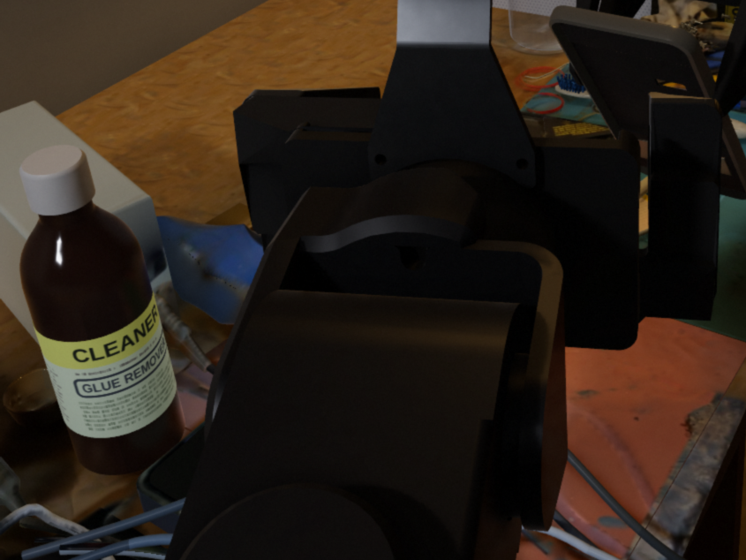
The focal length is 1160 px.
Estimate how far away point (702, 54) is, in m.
0.48
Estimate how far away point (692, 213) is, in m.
0.34
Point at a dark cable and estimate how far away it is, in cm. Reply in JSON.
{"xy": [624, 515], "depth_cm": 49.9}
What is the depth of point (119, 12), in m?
0.96
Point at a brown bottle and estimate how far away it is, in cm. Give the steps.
Pixel: (101, 269)
Edge pixels: (43, 355), (160, 323)
Apparent span = sqrt((160 - 43)^2 + (355 - 323)^2) = 121 px
Physical span ≈ 5.4 cm
Distance from the camera = focal length * physical span / apparent span = 1160 * 5.4 / 121 = 51.8 cm
